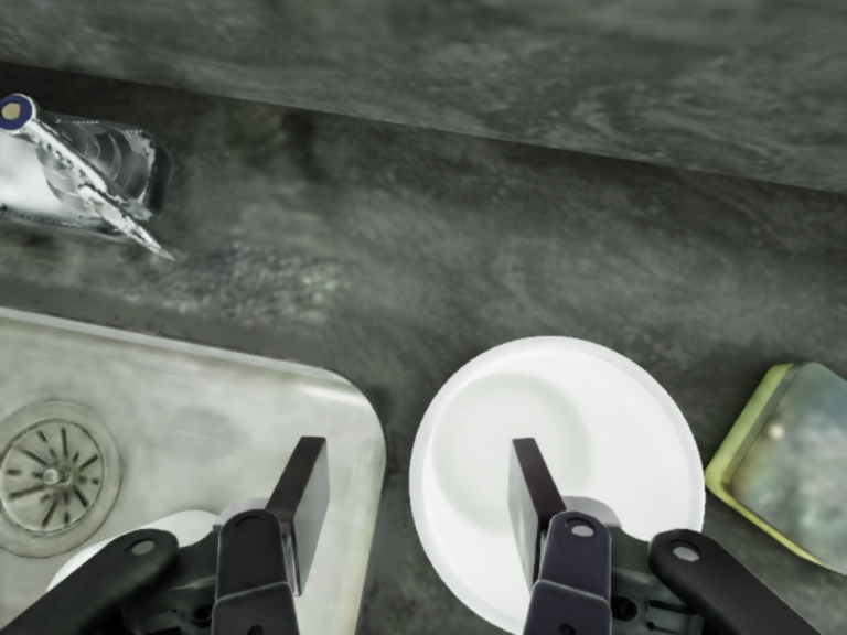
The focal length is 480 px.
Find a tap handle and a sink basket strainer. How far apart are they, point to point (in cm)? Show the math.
Tap handle: pixel (129, 221), depth ≈ 12.2 cm
Sink basket strainer: pixel (62, 484), depth ≈ 38.1 cm
Difference across the image ≈ 26.2 cm
Depth difference = 38.1 - 12.2 = 25.9 cm
Straight-line distance = sqrt(difference across the image^2 + depth difference^2) = sqrt(26.2^2 + 25.9^2) = 36.8 cm
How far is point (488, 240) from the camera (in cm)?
23.3
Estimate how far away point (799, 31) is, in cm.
15.1
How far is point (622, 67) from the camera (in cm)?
17.9
